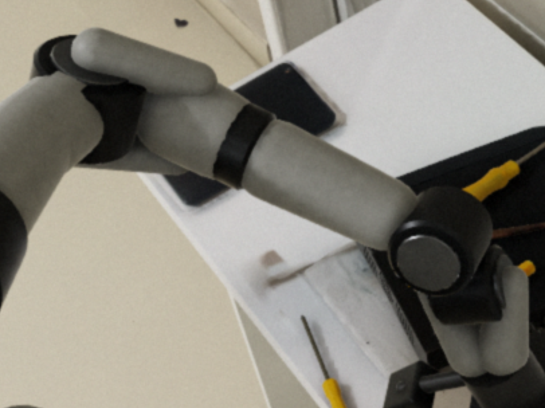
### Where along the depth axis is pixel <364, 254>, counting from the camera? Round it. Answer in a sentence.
The distance from the camera to pixel <364, 254> is 1.4 metres.

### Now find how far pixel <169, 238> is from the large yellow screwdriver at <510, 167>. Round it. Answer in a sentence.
The distance separating the large yellow screwdriver at <510, 167> and pixel <169, 238> is roughly 1.2 metres.

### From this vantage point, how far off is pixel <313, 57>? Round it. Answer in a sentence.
Along the camera's viewing axis, pixel <313, 57> is 1.6 metres out.

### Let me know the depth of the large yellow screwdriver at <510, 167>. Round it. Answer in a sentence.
Seen from the camera, the large yellow screwdriver at <510, 167> lies at a depth of 1.3 metres.

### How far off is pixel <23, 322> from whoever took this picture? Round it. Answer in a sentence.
In this image, the depth of pixel <23, 322> is roughly 2.4 metres.

